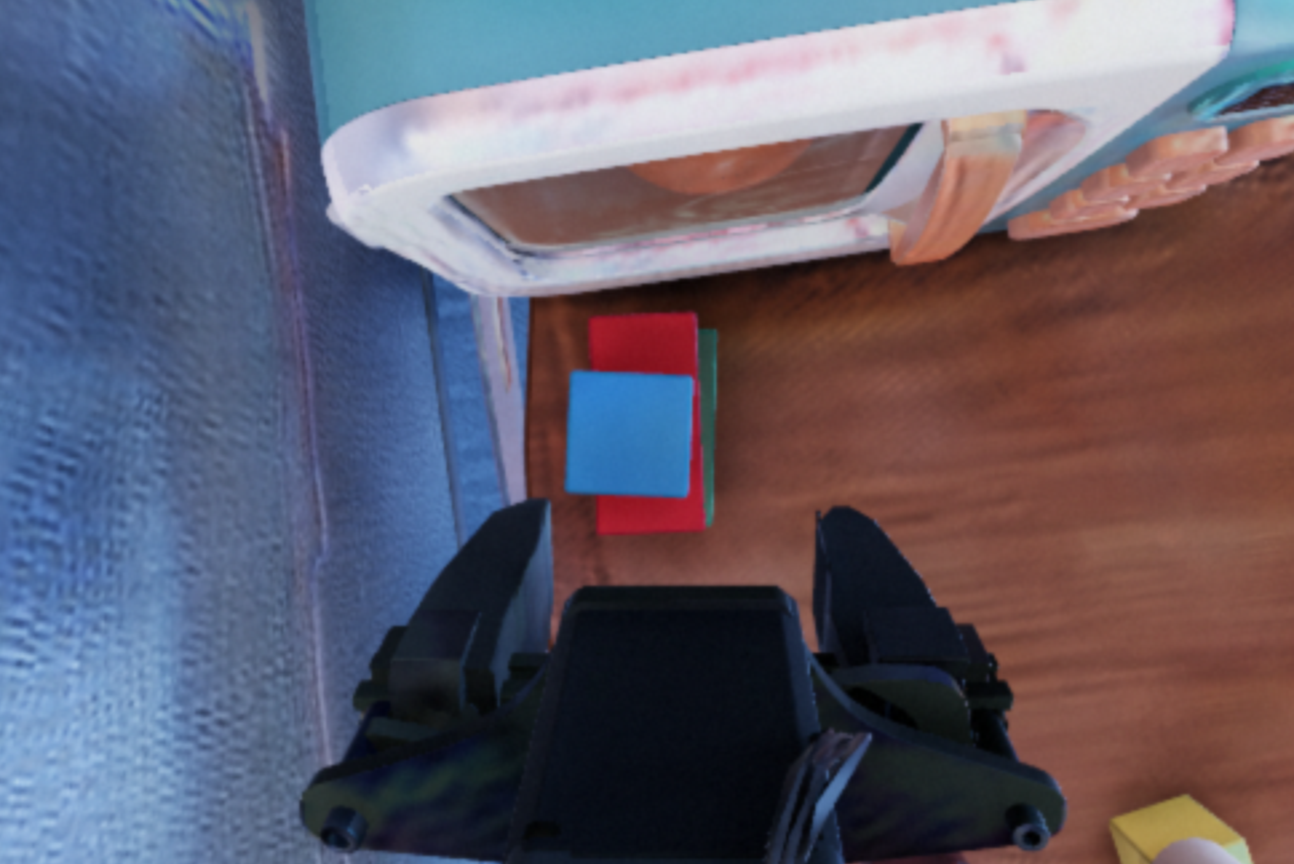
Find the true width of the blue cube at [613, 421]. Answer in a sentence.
That'd be about 2.9 cm.
